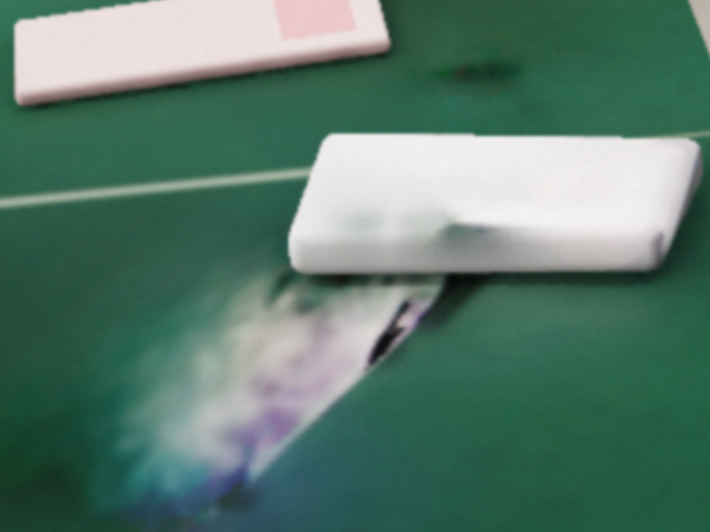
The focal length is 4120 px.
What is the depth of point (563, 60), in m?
1.651
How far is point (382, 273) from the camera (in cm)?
150.2
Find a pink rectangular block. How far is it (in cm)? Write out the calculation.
Pixel: (170, 32)
Edges: (14, 64), (380, 10)
Size in pixels = √((380 − 14)² + (64 − 10)²) = 370 px
True size ≈ 15.0 cm
Distance from the camera = focal length × true size / size in pixels = 4120 × 15.0 / 370 = 167.0 cm
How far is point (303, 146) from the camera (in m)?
1.594
